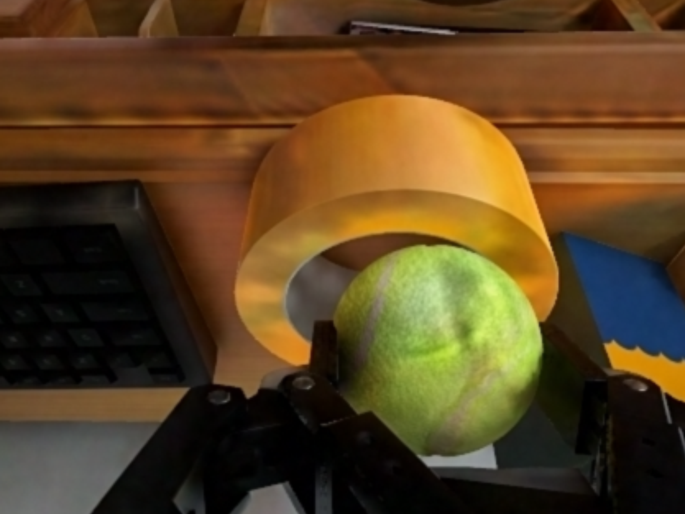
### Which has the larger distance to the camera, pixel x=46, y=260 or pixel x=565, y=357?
pixel x=46, y=260

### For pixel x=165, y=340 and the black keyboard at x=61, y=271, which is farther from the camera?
pixel x=165, y=340

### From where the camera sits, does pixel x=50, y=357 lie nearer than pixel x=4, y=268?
No

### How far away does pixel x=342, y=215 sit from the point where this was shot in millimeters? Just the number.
155

